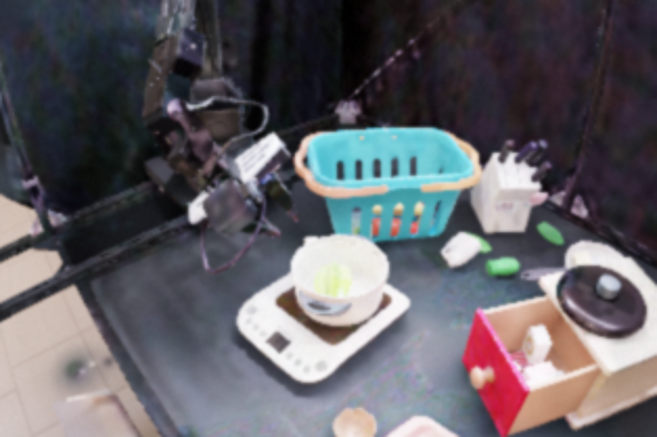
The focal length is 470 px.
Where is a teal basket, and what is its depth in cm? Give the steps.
Location: (450, 155)
Edges: (309, 189), (481, 179)
Size in the image = √((481 − 309)² + (189 − 179)²) = 172 px
Real size ≈ 24.7 cm
Distance = focal length × real size / size in the image = 470 × 24.7 / 172 = 67.5 cm
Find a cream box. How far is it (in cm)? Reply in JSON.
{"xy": [588, 362], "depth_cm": 46.5}
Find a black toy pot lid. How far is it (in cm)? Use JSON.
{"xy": [609, 297], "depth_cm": 44.0}
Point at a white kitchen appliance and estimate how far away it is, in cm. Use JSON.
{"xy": [268, 320], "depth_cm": 57.4}
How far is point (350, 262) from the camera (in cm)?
62.2
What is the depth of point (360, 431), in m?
0.474
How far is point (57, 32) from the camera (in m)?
0.639
